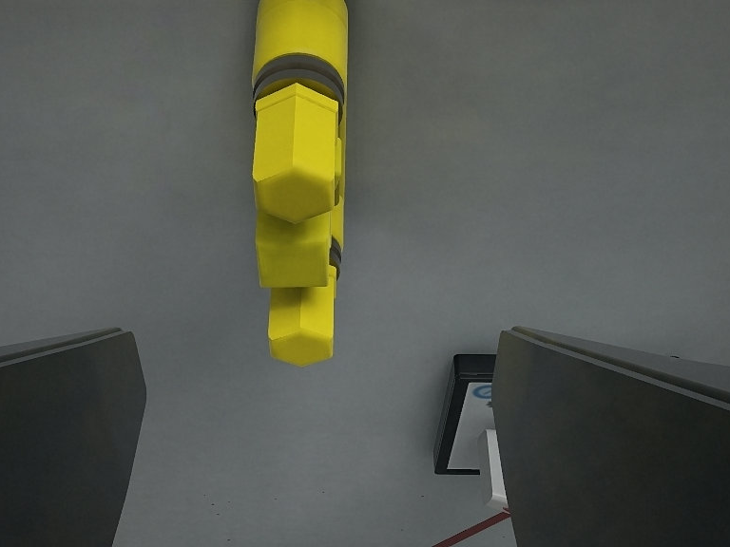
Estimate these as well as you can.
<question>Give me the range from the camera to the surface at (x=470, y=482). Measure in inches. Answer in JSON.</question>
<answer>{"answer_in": 10.1}</answer>
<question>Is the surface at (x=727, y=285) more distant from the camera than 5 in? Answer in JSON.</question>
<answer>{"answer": true}</answer>
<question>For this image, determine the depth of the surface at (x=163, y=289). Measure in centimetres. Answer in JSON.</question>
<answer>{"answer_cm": 17.8}</answer>
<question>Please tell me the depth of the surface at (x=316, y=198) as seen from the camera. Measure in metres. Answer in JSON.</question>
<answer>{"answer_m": 0.105}</answer>
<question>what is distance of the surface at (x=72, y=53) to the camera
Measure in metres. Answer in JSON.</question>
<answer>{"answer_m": 0.131}</answer>
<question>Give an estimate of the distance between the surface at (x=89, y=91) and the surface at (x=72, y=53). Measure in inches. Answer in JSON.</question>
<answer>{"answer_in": 0.3}</answer>
